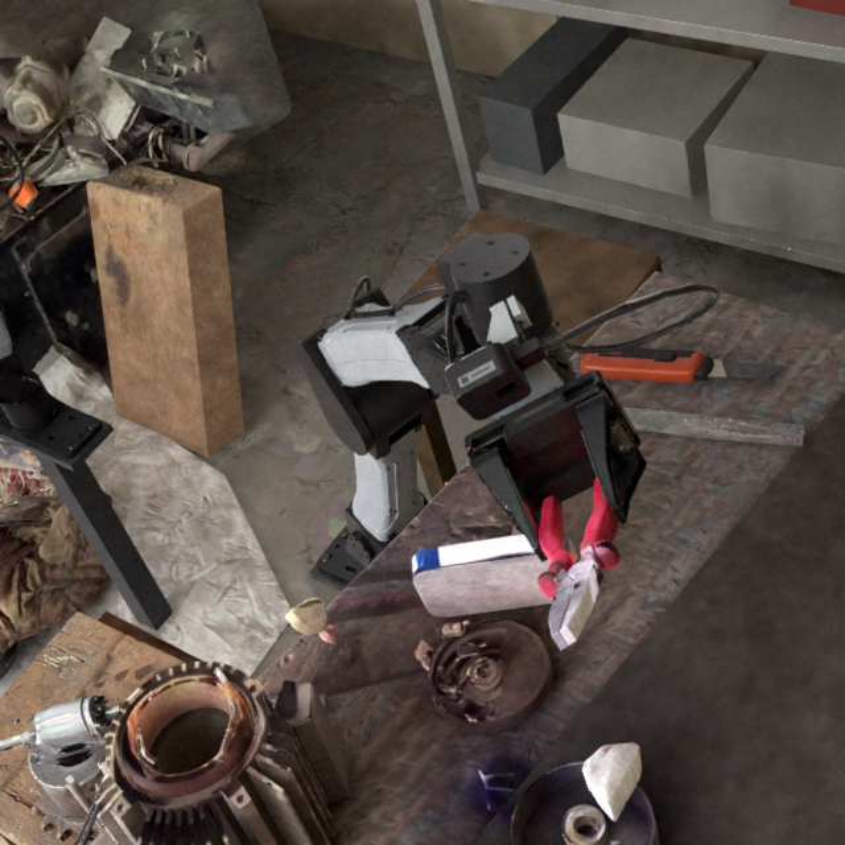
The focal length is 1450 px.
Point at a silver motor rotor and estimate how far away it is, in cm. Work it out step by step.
Pixel: (56, 732)
Edge pixels: (55, 705), (68, 755)
Span in the image = √((68 - 55)² + (755 - 705)²) = 52 px
True span ≈ 5.2 cm
Depth = focal length × true span / span in the image = 1450 × 5.2 / 52 = 145.0 cm
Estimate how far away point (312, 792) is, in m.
0.99
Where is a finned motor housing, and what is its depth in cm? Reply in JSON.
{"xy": [223, 761], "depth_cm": 94.7}
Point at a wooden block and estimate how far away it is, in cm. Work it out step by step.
Pixel: (151, 337)
Edge pixels: (151, 169), (186, 447)
Span in the image = √((186 - 151)² + (447 - 169)²) = 280 px
True span ≈ 48.8 cm
Depth = focal length × true span / span in the image = 1450 × 48.8 / 280 = 252.7 cm
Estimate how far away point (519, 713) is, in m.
1.06
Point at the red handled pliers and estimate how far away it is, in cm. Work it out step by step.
Pixel: (576, 582)
Edge pixels: (550, 563), (617, 564)
Span in the image = √((617 - 550)² + (564 - 563)²) = 67 px
True span ≈ 3.8 cm
Depth = focal length × true span / span in the image = 1450 × 3.8 / 67 = 82.2 cm
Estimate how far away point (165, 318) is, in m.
2.48
